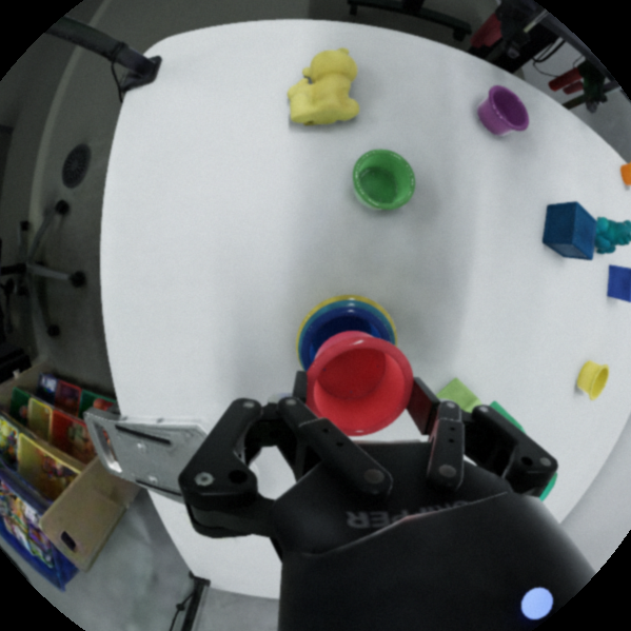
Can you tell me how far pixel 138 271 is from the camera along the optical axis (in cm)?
24.9

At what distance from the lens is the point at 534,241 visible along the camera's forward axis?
243 millimetres

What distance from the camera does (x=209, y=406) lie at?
0.936 feet

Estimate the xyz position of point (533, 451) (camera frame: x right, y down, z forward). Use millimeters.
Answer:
(91, 56, 74)

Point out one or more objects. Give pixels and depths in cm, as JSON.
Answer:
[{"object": "large yellow cup", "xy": [367, 301], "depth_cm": 21.2}, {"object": "yellow toy", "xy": [311, 105], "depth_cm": 19.1}, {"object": "chair", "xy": [78, 276], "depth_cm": 79.6}, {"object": "green cup", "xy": [394, 198], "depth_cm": 23.1}, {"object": "teal toy", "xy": [602, 245], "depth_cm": 21.8}, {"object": "blue block", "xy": [609, 294], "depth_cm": 25.0}]

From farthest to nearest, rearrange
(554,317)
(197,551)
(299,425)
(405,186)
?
(197,551), (554,317), (405,186), (299,425)

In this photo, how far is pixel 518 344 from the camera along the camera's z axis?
272 millimetres

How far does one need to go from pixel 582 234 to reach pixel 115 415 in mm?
650

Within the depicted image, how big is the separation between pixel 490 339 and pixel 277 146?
1.034ft

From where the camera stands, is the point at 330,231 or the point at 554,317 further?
the point at 554,317

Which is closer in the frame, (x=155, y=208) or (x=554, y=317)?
(x=155, y=208)

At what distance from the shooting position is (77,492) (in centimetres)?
39.9

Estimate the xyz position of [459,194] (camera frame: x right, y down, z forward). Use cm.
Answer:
(15.3, -12.7, 23.3)

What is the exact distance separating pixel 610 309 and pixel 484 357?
1.073 ft

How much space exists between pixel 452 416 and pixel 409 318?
0.165 meters

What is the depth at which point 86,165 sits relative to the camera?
727 mm

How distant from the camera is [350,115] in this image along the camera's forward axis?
0.203m

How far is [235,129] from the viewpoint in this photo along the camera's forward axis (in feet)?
0.711
